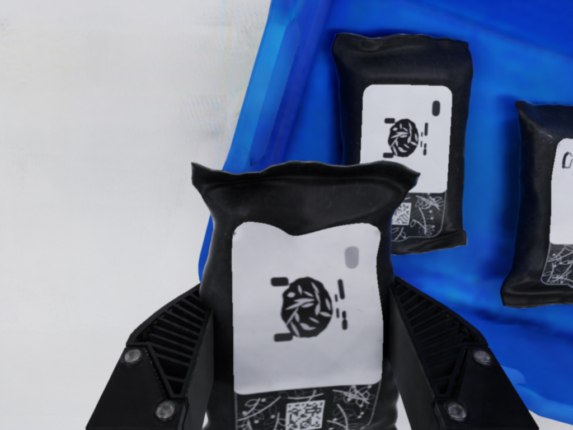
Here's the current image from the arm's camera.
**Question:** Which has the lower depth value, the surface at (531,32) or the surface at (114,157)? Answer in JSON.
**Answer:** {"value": "surface at (531,32)"}

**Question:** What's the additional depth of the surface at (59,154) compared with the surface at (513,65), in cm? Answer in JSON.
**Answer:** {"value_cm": 5.1}

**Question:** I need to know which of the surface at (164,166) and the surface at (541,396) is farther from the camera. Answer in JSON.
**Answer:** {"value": "surface at (164,166)"}

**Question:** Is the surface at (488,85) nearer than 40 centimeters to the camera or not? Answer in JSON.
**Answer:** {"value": true}

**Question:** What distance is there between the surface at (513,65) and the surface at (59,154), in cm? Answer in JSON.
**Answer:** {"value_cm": 34.1}

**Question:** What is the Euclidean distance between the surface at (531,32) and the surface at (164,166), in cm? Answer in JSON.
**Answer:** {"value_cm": 27.4}

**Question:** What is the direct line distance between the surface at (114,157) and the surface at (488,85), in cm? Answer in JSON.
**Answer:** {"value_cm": 28.1}

